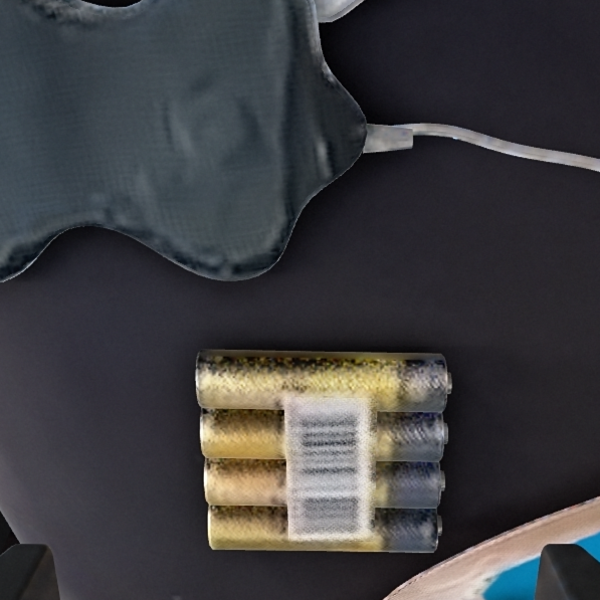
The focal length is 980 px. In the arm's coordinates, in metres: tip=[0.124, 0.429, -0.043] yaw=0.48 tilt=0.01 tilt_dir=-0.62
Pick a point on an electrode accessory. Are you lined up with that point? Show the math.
Electrode accessory: pixel (388, 139)
Going straight down, the gripper lands at: (300, 354)
Gap right in the image ≈ 0.013 m
Gap up in the image ≈ 0.036 m
Image right, in the arm's axes = (cos(yaw), sin(yaw)) = (cos(0.48), sin(0.48)) = (0.887, 0.462)
Image up, in the arm's axes = (-sin(yaw), cos(yaw)) = (-0.462, 0.887)
Move = gap right × image right + gap up × image up = 0.013 × (0.887, 0.462) + 0.036 × (-0.462, 0.887) = (-0.005, 0.038) m
New position = tip + move = (0.124, 0.429) + (-0.005, 0.038) = (0.119, 0.467) m
Length of the move = √((-0.005)² + 0.038²) = 0.038 m
Lined up (within 0.02 m)? 0.038 ≥ 0.02, so no
